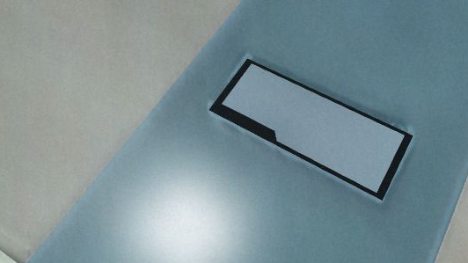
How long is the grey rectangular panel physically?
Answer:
25.8 cm
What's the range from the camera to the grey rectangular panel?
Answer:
59.0 cm
